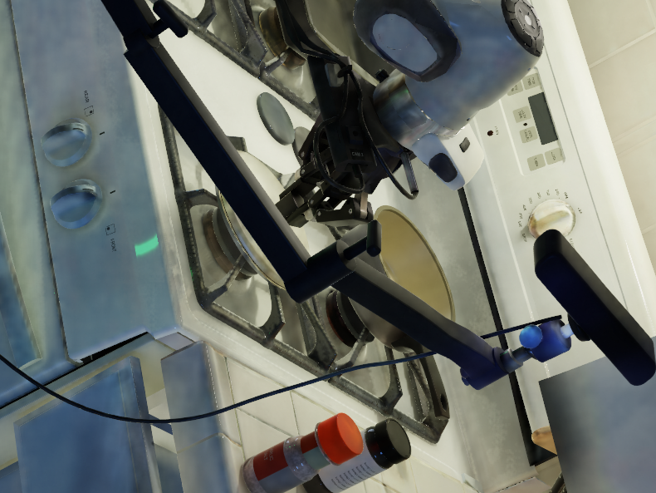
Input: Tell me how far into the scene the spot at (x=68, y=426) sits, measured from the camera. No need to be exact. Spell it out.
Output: two hundred forty-four centimetres
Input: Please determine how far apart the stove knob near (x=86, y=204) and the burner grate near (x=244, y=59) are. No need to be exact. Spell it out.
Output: forty centimetres
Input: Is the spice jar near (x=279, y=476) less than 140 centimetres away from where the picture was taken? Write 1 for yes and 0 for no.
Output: 0
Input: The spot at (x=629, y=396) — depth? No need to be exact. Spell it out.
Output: two hundred forty-four centimetres
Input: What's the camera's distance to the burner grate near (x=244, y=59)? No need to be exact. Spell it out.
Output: two hundred eighty-five centimetres
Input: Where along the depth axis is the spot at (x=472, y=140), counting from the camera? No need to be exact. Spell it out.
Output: two hundred fifty-two centimetres
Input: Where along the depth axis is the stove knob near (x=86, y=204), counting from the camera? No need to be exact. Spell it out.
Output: two hundred fifty-one centimetres
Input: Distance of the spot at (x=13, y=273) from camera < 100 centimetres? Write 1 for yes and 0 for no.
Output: 0
